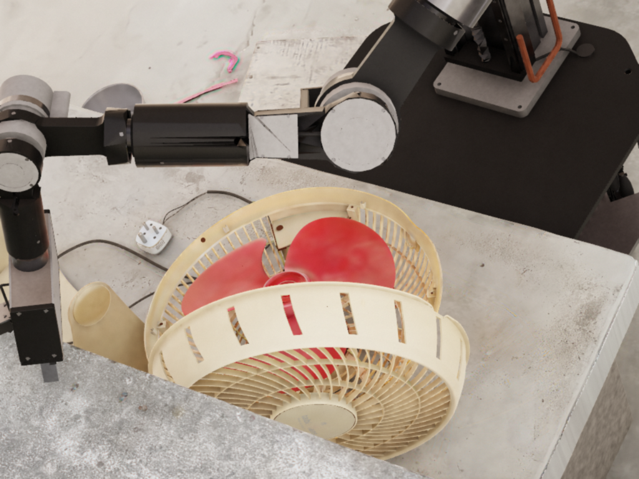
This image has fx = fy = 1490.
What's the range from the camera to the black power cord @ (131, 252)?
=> 2.27 metres
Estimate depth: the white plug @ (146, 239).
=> 2.26 metres
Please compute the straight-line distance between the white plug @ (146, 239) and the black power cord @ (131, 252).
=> 0.03 metres
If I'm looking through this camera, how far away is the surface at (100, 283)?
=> 1.91 metres
